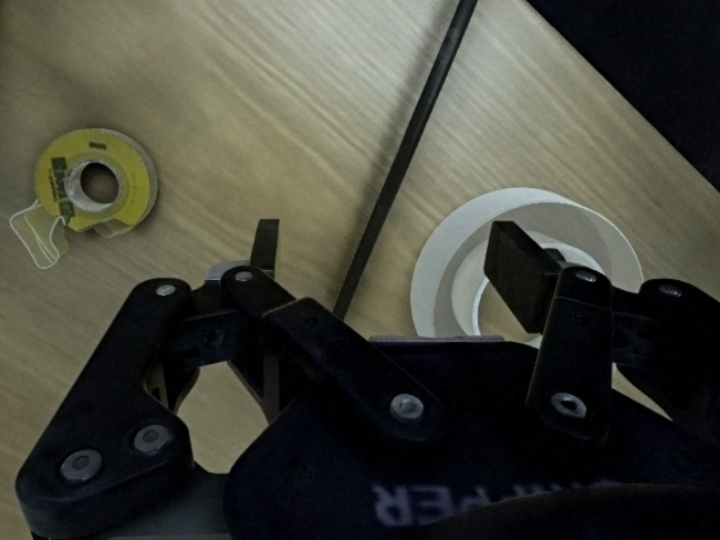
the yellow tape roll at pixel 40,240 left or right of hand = left
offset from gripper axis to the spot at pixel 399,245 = right: 2.8 centimeters and down: 4.9 centimeters
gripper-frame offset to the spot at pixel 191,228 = left: 9.1 centimeters, down: 3.4 centimeters and forward: 8.1 centimeters
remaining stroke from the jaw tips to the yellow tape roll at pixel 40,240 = 6.0 centimeters
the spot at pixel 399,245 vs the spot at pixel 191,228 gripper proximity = the spot at pixel 399,245
